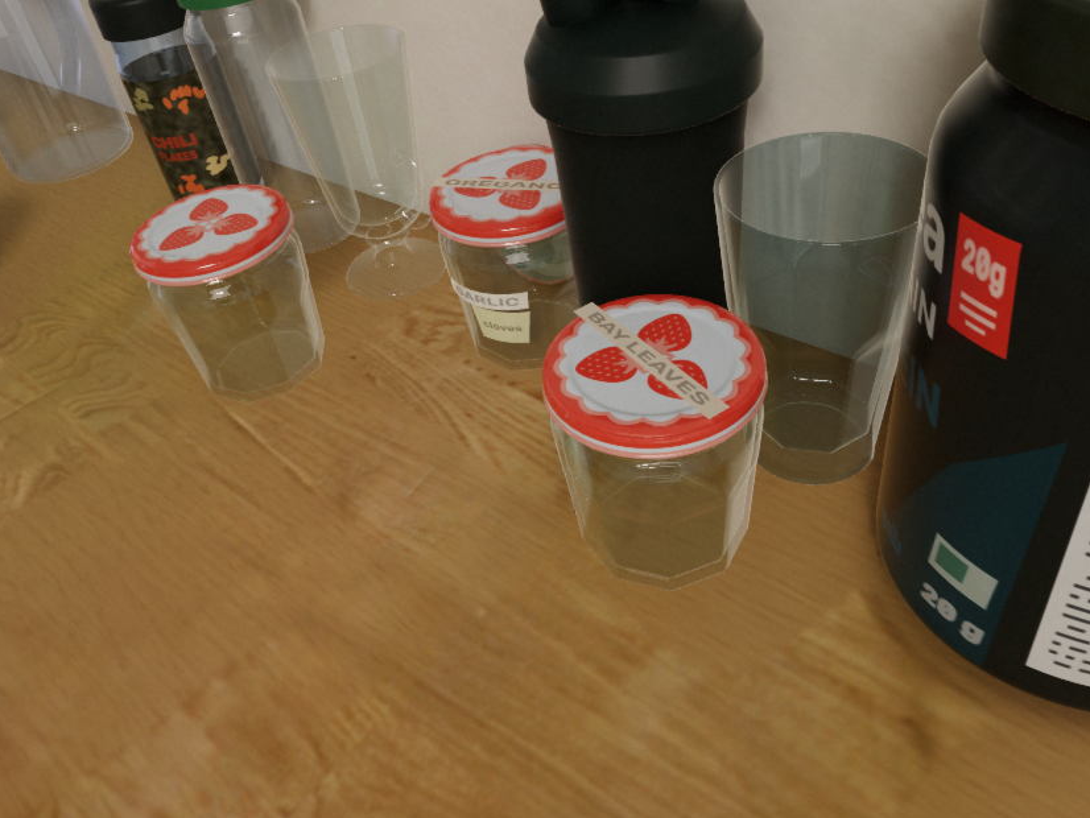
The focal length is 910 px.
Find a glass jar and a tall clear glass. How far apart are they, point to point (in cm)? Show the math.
Glass jar: at (260, 350), depth ≈ 47.5 cm
Tall clear glass: at (339, 132), depth ≈ 48.1 cm
Gap across the image ≈ 12.1 cm
Depth gap = 48.1 - 47.5 = 0.6 cm
Total distance = √(gap across the image² + depth gap²) = √(12.1² + 0.6²) = 12.1 cm
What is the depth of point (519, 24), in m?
0.47
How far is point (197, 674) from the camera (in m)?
0.37
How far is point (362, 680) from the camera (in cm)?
35.5
